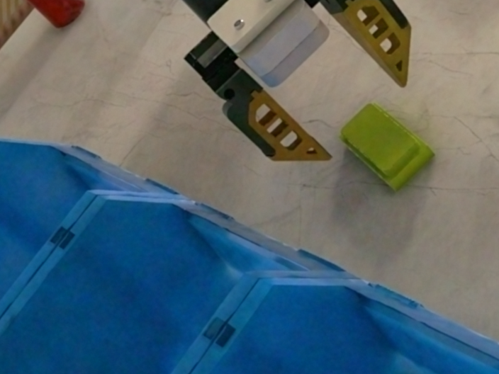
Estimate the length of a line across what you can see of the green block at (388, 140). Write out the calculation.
Physical size ≈ 3.2 cm
Endpoints: (367, 165), (403, 125)
Size in the image = sqrt((403 - 367)^2 + (165 - 125)^2) = 54 px
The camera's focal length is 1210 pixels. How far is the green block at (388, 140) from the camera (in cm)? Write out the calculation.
Depth = focal length * physical size / size in the image = 1210 * 3.2 / 54 = 71.7 cm
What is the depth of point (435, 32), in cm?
78.1
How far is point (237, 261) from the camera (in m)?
0.691
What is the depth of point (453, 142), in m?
0.706
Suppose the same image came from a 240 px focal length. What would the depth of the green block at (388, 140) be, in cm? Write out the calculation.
Depth = focal length * physical size / size in the image = 240 * 3.2 / 54 = 14.2 cm
